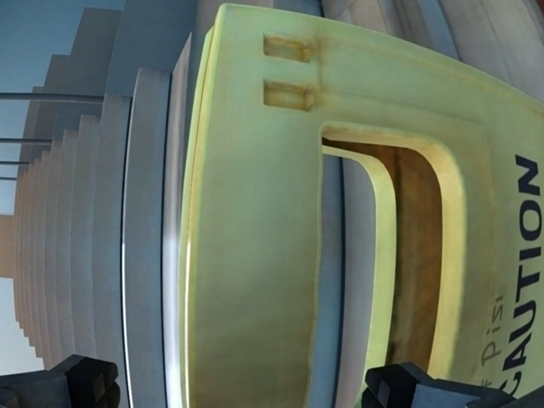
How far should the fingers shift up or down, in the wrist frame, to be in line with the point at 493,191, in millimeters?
Up 64 mm

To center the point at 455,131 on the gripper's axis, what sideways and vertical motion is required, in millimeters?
Right 84 mm, up 87 mm

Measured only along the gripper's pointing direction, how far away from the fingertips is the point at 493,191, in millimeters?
18 mm

